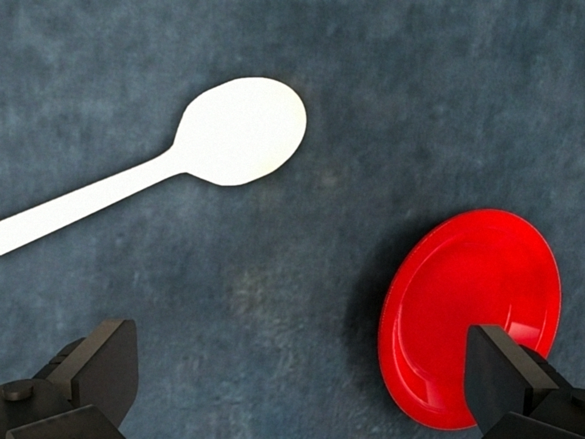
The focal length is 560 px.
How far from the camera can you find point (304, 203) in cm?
21.6

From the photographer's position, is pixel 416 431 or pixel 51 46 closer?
pixel 51 46

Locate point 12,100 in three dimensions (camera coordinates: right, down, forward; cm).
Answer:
(-8.5, -3.6, 17.1)

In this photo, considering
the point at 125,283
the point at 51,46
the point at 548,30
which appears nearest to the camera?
the point at 51,46

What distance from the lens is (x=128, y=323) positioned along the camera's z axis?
139 mm

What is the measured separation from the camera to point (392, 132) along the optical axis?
0.227 metres

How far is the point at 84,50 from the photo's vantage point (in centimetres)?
17.7

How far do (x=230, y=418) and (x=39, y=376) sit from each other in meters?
0.114

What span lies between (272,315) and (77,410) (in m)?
0.136

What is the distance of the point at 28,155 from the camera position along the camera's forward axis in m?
0.175

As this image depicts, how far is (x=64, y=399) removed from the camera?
9.8 cm

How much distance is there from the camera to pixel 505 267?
0.257 m

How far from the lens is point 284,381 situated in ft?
0.740

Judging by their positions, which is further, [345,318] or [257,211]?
[345,318]

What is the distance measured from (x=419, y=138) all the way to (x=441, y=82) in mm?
25

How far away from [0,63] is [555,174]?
0.236 metres

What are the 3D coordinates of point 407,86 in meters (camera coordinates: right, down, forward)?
(0.046, -0.054, 0.226)
